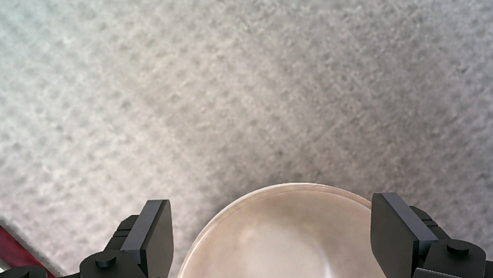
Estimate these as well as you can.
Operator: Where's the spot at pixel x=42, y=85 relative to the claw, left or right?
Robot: left
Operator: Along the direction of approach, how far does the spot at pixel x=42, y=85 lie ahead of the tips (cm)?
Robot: 10.7 cm
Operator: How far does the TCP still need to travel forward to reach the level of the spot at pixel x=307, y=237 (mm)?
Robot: 94 mm
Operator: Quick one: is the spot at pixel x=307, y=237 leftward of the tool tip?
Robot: no
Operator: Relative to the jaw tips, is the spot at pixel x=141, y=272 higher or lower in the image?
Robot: lower
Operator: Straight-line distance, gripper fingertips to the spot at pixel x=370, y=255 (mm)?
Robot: 111 mm
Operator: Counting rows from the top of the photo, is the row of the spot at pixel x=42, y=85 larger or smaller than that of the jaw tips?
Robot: smaller
